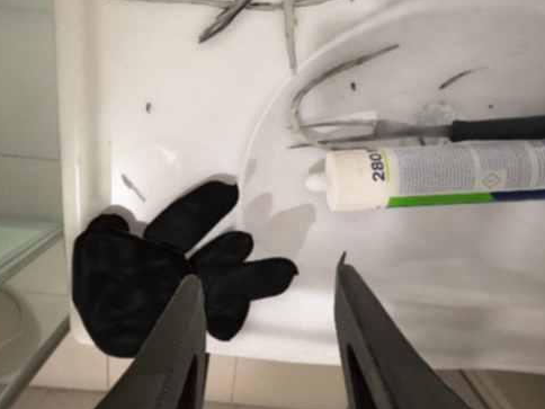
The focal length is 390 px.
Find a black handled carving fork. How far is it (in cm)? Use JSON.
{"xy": [512, 132], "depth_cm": 30.1}
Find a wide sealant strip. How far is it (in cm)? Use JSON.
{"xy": [289, 2], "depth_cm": 22.3}
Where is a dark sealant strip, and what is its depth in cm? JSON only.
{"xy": [214, 30], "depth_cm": 22.6}
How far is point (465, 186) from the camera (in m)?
0.288
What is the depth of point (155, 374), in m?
0.071
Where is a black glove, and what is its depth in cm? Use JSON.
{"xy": [127, 270], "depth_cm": 25.1}
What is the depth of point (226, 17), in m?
0.224
